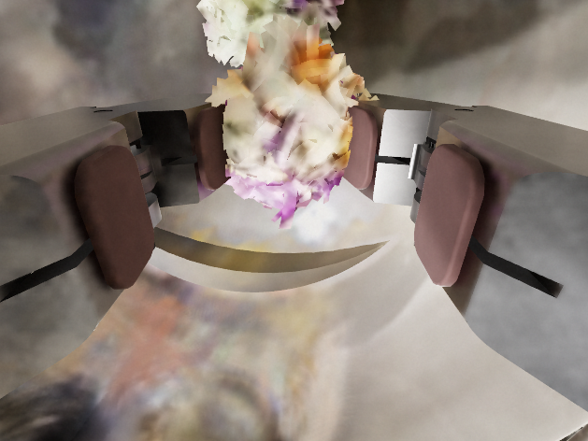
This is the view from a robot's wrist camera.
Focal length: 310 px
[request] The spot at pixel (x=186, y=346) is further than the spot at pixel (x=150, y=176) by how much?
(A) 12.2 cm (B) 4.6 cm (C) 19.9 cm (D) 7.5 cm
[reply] (A)
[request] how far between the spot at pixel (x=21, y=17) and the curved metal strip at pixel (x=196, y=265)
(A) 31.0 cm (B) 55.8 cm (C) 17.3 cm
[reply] (C)
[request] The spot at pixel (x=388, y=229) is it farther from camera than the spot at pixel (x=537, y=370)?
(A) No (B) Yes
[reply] (B)
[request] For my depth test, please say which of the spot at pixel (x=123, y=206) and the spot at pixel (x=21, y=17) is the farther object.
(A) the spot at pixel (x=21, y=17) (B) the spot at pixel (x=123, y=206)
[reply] (A)
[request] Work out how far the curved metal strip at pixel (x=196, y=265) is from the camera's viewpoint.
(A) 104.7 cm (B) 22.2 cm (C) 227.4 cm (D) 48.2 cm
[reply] (B)
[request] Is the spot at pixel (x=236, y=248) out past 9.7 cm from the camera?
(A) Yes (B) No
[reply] (A)
